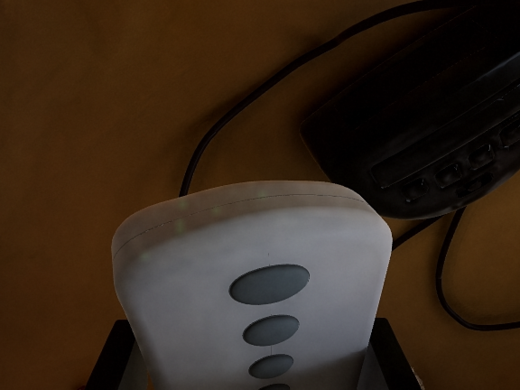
What is the lateral distance, with direction, from the gripper tips to the black corded gadget seen at (456, 100)?
A: 77 millimetres left
B: 77 millimetres right
=> B
From the gripper's perspective, how far above or below its aim is the black corded gadget seen at (456, 100)?
A: 59 millimetres up
B: 59 millimetres down
=> A
Would a 110 millimetres advance of the TCP along its approach vector fall short of the black corded gadget seen at (456, 100)?
A: Yes
B: No
=> B
